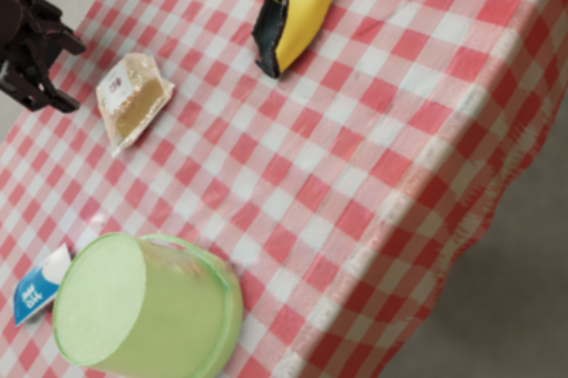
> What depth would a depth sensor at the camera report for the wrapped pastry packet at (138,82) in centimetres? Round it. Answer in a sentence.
The image puts the wrapped pastry packet at (138,82) at a depth of 79 centimeters.
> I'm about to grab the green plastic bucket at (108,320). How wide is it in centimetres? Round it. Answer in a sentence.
The width across the green plastic bucket at (108,320) works out to 16 centimeters.
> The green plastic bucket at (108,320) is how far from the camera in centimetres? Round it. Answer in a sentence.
From the viewpoint of this photo, the green plastic bucket at (108,320) is 55 centimeters away.
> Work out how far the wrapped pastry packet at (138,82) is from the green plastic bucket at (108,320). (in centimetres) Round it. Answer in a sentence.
From the wrapped pastry packet at (138,82) to the green plastic bucket at (108,320) it is 35 centimeters.
